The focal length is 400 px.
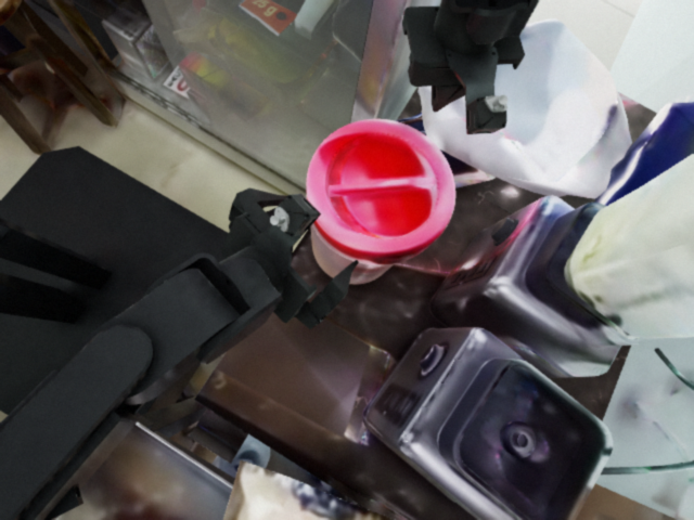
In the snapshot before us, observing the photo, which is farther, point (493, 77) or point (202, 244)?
point (202, 244)

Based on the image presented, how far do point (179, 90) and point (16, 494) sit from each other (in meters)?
1.276

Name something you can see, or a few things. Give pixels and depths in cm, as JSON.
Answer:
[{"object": "wooden stool", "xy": [55, 50], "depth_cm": 122.2}, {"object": "black machine", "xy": [513, 456], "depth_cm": 40.6}]

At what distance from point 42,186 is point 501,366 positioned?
45.56 inches

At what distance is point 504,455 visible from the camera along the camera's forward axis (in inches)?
15.96

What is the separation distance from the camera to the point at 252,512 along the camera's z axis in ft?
1.050

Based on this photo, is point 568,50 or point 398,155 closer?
point 398,155

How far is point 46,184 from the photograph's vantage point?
1.027m

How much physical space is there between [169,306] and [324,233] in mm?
182

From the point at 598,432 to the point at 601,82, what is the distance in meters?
0.428

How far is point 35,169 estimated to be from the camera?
1.034m

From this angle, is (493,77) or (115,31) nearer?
(493,77)

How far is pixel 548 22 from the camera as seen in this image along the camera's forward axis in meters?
0.530

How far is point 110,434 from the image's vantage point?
27.3cm

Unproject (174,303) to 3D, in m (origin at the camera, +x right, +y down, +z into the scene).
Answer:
(-0.133, 0.034, 0.310)

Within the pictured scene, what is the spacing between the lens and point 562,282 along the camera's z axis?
45.7 centimetres

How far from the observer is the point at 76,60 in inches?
51.68

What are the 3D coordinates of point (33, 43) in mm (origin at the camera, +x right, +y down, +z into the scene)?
(-779, -537, 999)
